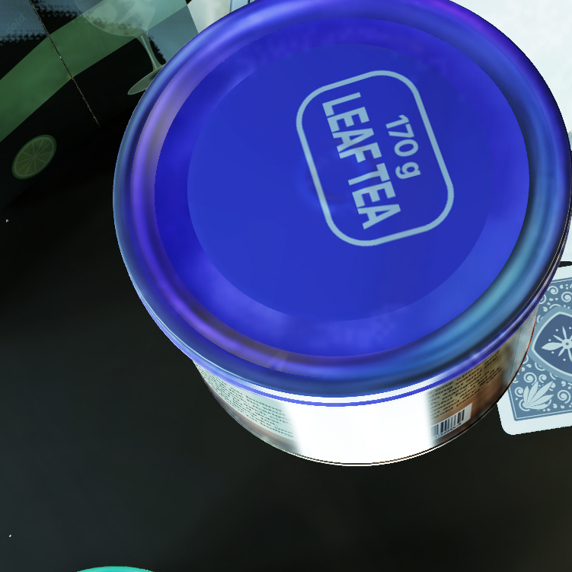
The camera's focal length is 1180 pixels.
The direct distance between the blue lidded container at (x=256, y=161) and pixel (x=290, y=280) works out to 3 centimetres.
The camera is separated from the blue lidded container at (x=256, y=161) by 23 centimetres.
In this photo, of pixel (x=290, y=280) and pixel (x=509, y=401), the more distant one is pixel (x=509, y=401).
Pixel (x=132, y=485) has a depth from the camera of 45 centimetres.
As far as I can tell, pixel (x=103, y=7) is 45 centimetres from the camera.
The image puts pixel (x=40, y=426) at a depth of 46 centimetres.
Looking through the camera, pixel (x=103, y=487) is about 45 centimetres away.
